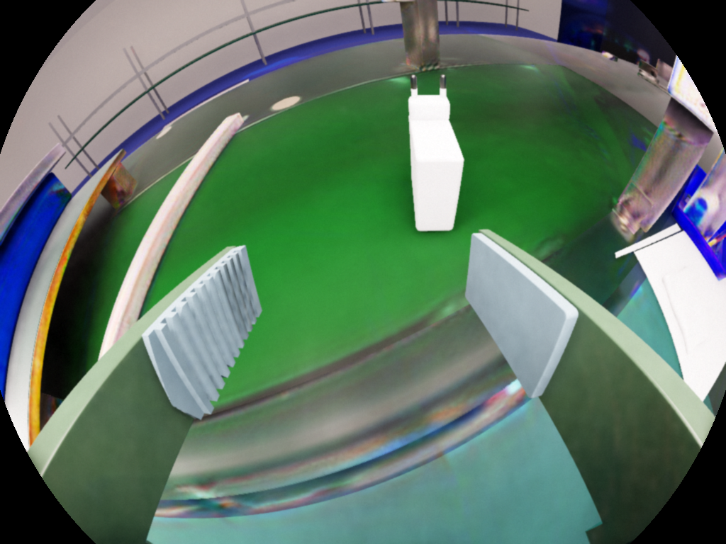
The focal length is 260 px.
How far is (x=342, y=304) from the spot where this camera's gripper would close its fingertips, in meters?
0.084

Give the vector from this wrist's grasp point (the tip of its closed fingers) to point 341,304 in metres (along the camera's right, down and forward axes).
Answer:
(-0.012, 0.020, 0.080)

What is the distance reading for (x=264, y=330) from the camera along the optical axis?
0.160m

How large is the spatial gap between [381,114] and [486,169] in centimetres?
15.0

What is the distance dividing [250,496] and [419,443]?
104 millimetres

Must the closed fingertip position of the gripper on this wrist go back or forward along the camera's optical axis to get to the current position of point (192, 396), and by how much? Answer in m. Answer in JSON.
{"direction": "back", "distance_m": 0.037}

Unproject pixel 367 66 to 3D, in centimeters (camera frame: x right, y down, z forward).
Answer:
(0.9, -39.0, 39.4)

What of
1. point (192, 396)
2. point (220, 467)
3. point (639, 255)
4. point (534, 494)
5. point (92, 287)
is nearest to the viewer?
point (192, 396)

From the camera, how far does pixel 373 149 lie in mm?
237

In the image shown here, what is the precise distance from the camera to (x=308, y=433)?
0.120 metres

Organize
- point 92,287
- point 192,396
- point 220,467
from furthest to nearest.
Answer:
point 92,287, point 220,467, point 192,396

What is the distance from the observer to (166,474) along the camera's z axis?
29 millimetres

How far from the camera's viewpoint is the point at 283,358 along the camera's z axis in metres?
0.148

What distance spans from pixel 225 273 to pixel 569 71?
0.785m

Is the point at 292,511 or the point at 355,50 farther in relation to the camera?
the point at 355,50

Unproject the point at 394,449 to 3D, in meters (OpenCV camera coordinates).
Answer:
(0.016, 0.090, 0.112)

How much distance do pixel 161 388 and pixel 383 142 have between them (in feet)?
0.860

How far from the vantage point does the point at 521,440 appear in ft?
0.336

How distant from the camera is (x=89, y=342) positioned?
0.180m

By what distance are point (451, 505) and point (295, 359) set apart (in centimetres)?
12.3

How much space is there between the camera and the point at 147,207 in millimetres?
280

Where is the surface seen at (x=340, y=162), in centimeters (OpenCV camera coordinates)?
(-2.1, -10.4, 23.4)

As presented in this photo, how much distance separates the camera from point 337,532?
91 millimetres

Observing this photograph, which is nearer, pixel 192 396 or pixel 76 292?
pixel 192 396

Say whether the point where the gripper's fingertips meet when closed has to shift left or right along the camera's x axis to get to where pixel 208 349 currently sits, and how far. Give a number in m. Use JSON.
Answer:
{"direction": "left", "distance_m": 0.035}

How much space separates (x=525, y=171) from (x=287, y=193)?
0.219 m

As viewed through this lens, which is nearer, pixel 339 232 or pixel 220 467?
pixel 220 467
